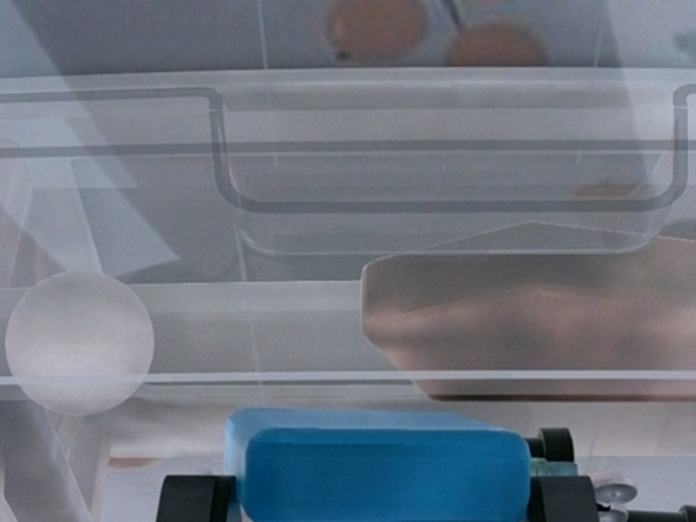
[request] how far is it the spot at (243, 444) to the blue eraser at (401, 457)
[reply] 1.6 centimeters
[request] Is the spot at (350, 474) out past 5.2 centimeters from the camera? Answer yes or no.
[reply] yes
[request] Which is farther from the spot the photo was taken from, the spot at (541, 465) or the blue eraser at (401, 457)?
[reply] the spot at (541, 465)
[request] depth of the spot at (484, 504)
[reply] 11.4 centimeters
